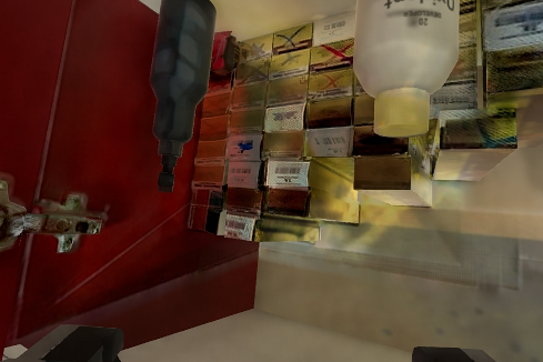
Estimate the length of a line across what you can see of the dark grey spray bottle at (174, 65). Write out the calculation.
True span ≈ 5.4 cm
Endpoints: (152, 62), (209, 70)
Span in pixels = √((209 - 152)² + (70 - 62)²) = 58 px
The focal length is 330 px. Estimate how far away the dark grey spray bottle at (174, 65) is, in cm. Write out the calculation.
Distance = focal length × true span / span in pixels = 330 × 5.4 / 58 = 30.7 cm
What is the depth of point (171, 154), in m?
0.31
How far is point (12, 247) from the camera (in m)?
0.23
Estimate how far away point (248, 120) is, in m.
0.37
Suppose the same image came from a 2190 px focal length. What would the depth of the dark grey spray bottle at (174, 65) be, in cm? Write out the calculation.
Distance = focal length × true span / span in pixels = 2190 × 5.4 / 58 = 203.9 cm
